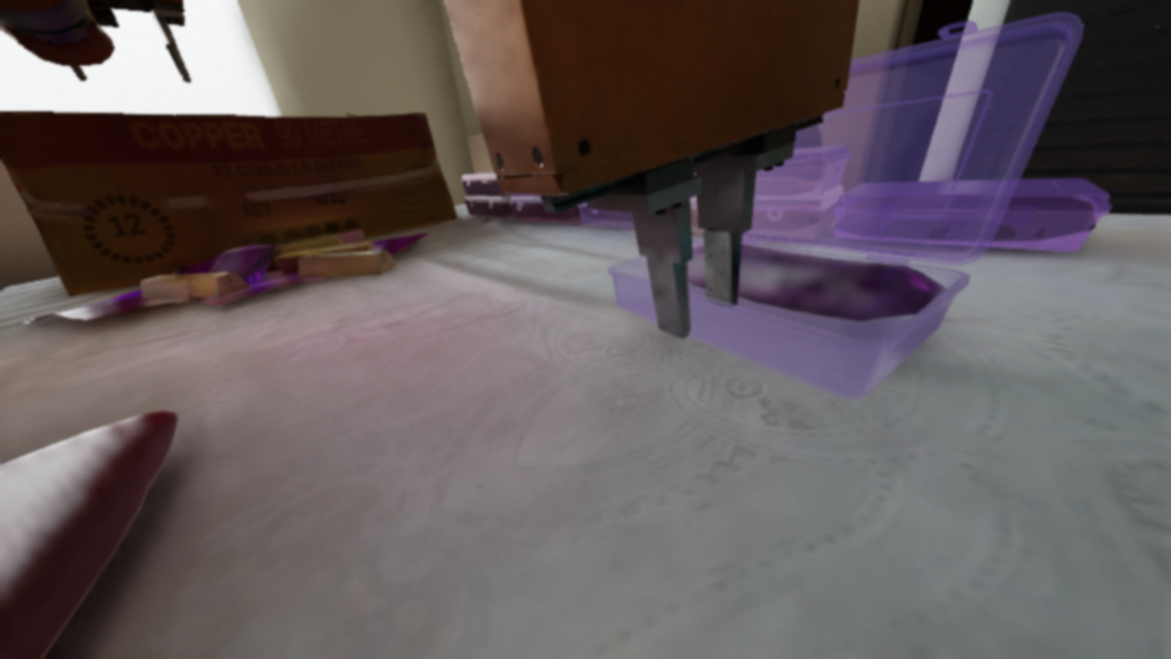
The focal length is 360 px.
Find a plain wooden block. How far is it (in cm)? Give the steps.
Location: (320, 261)
Endpoints: (299, 266), (394, 261)
Apparent size = √((394 − 299)² + (266 − 261)²) = 95 px
Real size ≈ 10.0 cm
Depth = focal length × real size / apparent size = 360 × 10.0 / 95 = 37.9 cm
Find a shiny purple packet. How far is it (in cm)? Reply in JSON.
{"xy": [872, 284], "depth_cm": 16.2}
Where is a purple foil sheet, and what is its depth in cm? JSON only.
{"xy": [273, 276], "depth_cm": 41.0}
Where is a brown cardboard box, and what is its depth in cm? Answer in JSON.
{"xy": [90, 202], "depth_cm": 39.6}
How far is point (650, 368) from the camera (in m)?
0.18
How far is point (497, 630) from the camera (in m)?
0.09
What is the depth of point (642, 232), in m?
0.16
